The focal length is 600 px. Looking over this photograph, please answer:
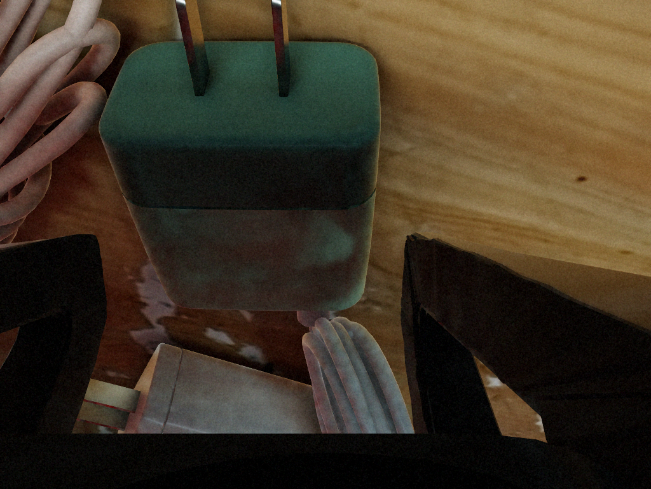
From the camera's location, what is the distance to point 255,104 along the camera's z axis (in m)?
0.089

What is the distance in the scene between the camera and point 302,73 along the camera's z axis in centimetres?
9.4

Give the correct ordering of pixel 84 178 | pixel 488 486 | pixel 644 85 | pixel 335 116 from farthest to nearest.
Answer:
1. pixel 84 178
2. pixel 644 85
3. pixel 335 116
4. pixel 488 486

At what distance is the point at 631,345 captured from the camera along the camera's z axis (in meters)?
0.029

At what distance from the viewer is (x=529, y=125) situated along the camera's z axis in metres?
0.115

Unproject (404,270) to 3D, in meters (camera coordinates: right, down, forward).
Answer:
(0.013, 0.004, 0.097)

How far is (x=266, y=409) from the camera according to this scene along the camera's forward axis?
16.3cm

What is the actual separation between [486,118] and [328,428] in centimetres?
8.8

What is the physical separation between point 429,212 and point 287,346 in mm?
62

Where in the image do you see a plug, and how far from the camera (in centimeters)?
(292, 140), 8.4 centimeters

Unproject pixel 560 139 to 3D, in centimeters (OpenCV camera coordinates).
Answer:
(4.6, -2.1, 11.7)

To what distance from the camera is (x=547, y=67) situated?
107mm

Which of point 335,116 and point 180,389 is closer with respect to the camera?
point 335,116

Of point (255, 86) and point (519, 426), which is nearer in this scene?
point (255, 86)

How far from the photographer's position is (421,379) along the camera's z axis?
82 mm

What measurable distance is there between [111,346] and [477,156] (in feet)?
0.382

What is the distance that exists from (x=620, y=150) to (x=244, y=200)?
7.7cm

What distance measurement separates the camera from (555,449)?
0.058 ft
